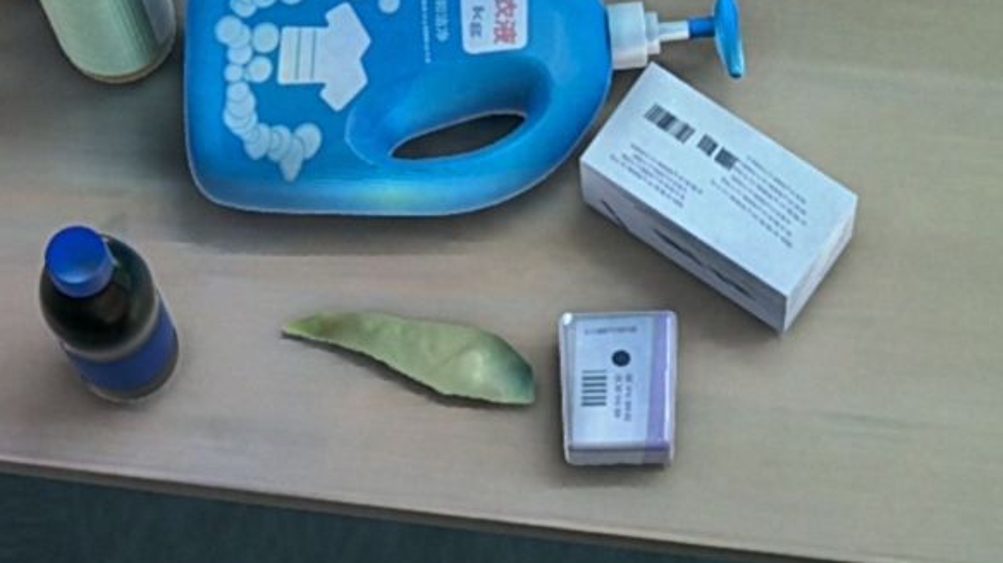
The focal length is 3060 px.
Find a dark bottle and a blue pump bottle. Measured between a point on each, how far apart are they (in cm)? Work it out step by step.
Dark bottle: pixel (123, 326), depth ≈ 146.5 cm
Blue pump bottle: pixel (334, 85), depth ≈ 154.4 cm
Gap across the image ≈ 15.9 cm
Depth gap = 154.4 − 146.5 = 7.9 cm
Distance = √(gap across the image² + depth gap²) = √(15.9² + 7.9²) = 17.8 cm
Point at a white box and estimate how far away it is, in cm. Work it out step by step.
Position in the image: (680, 185)
Edge pixels: (606, 122), (828, 270)
Size in the image = √((828 − 606)² + (270 − 122)²) = 267 px
Actual size ≈ 13.3 cm
Distance = focal length × actual size ÷ size in the image = 3060 × 13.3 ÷ 267 = 152.4 cm
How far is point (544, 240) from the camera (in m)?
1.57
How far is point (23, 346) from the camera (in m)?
1.58
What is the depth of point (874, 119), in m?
1.57
